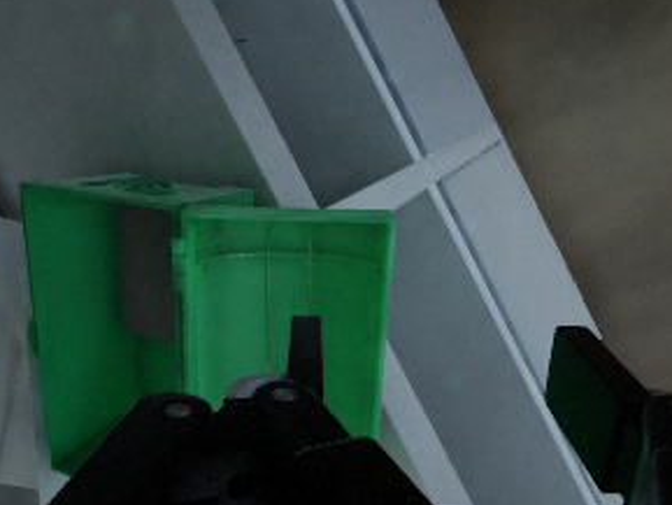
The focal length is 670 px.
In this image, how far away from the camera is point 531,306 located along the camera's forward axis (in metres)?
0.564

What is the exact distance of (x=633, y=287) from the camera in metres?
0.836

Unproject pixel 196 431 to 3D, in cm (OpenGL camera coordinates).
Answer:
(-2.3, -2.9, -10.6)

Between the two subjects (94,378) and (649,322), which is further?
(649,322)

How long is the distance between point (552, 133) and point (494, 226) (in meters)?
0.315

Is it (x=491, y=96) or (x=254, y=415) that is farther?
(x=491, y=96)

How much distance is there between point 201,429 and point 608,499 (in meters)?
0.511

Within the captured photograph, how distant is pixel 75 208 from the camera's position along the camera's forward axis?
11.55 inches

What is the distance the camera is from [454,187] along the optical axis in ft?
1.689

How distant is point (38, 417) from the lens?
0.303 m

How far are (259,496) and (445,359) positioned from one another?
40.5cm

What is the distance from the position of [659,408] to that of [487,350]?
0.379 metres

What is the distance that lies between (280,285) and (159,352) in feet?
0.300

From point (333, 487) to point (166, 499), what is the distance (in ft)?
0.125

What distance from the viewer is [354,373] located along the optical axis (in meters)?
0.293

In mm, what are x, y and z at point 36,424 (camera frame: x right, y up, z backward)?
(-140, -80, -302)

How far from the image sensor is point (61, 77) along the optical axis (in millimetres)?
325

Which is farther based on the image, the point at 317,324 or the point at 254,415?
the point at 317,324

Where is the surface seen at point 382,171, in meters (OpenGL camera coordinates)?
(0.033, 0.058, -0.489)

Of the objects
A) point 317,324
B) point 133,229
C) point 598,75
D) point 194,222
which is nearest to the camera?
point 317,324

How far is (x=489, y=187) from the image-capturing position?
1.975ft

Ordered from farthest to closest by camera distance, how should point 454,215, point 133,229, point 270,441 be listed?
point 454,215, point 133,229, point 270,441

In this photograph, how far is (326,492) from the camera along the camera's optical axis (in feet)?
0.288
